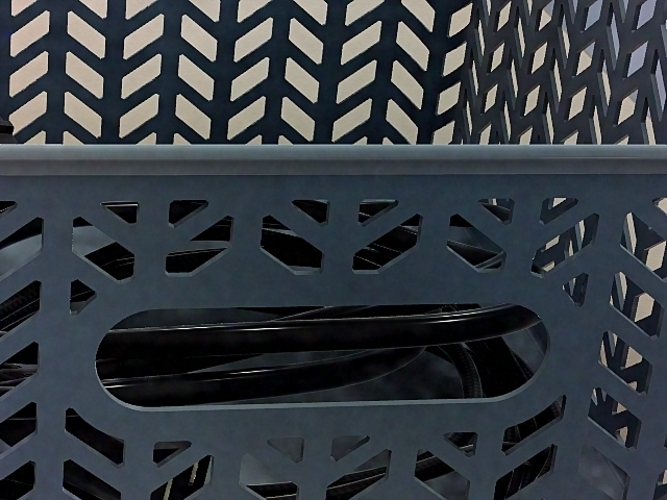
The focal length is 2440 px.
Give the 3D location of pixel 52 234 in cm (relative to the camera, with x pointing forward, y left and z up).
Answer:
(42.4, 4.9, 0.3)

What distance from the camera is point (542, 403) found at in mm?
463

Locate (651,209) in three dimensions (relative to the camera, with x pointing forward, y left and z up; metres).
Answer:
(0.448, -0.058, 0.007)

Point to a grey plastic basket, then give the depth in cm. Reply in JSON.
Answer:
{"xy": [575, 331], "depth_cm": 45.7}

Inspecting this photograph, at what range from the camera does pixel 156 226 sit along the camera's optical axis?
428 mm

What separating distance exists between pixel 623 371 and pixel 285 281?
171 millimetres

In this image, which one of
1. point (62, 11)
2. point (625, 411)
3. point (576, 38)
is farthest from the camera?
point (62, 11)

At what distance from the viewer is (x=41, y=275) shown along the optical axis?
428mm

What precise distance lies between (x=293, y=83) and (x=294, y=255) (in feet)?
0.650

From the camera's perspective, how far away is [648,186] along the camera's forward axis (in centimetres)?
44.6

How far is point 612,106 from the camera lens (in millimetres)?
604

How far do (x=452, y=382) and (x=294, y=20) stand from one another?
0.980 feet

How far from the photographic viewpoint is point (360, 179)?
0.432 metres

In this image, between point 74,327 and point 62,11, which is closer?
point 74,327

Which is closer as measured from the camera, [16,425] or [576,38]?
[16,425]

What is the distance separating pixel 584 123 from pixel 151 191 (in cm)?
22.2

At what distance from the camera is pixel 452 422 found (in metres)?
0.461

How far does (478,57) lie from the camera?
0.713 m
